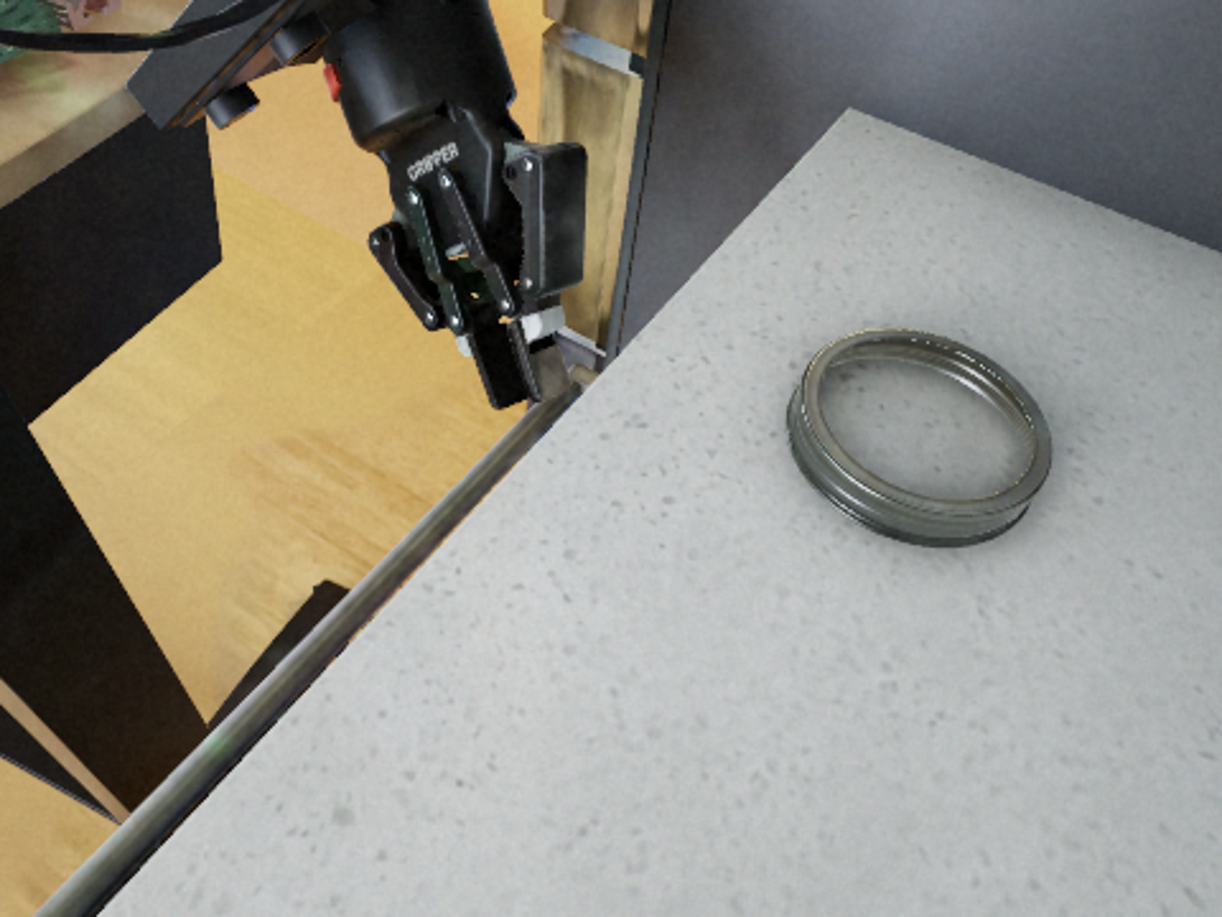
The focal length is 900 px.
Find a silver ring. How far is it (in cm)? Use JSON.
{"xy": [856, 490], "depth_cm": 28.9}
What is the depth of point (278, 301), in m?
1.629
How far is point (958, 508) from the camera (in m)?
0.282
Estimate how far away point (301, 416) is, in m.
1.467
